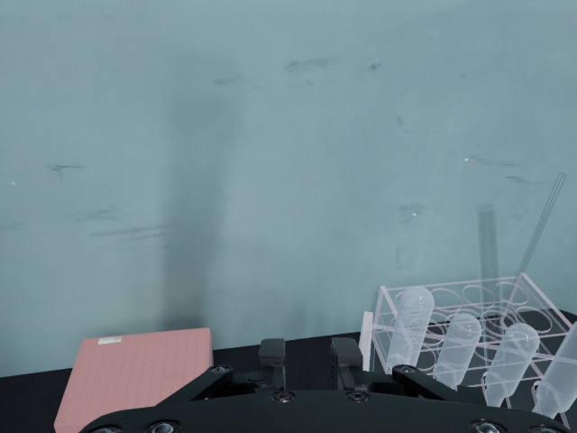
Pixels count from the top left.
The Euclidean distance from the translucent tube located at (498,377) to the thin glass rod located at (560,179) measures 26 cm.
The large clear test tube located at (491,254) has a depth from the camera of 35 cm.
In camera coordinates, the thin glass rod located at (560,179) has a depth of 38 cm.
